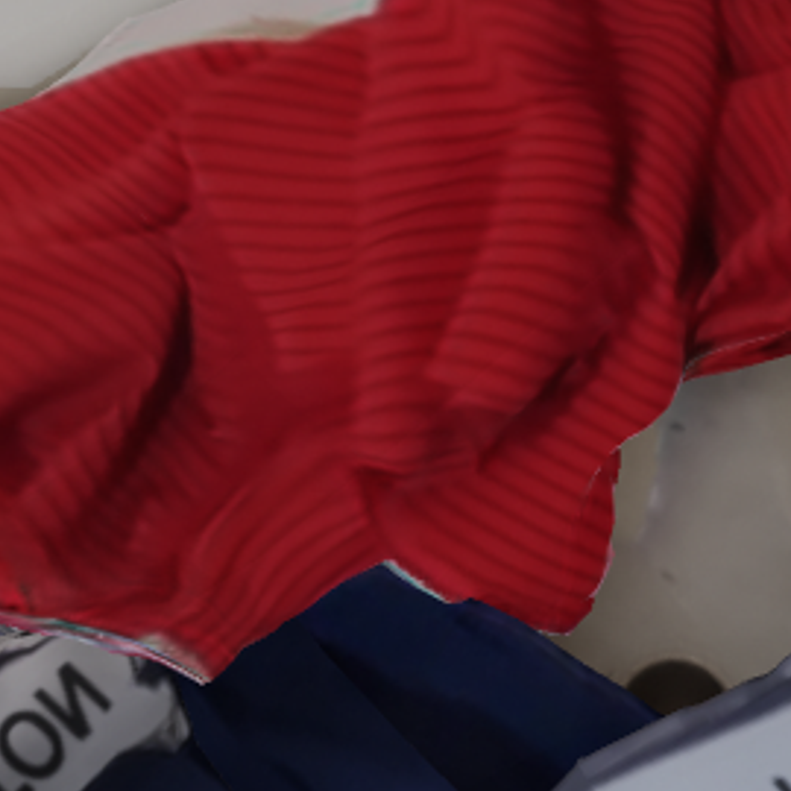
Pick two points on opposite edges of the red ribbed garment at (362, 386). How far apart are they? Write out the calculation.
Physical size: about 14.0 cm
Edge pixels: (175, 3), (465, 598)
Size in the image = sqrt((465 - 175)^2 + (598 - 3)^2) = 662 px
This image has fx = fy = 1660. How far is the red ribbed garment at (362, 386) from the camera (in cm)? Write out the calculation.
Depth = focal length * physical size / size in the image = 1660 * 14.0 / 662 = 35.1 cm
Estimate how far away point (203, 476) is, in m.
0.32
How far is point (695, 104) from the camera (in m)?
0.33
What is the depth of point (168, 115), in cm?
34.7
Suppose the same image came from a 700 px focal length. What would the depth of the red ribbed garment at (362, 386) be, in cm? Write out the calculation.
Depth = focal length * physical size / size in the image = 700 * 14.0 / 662 = 14.8 cm
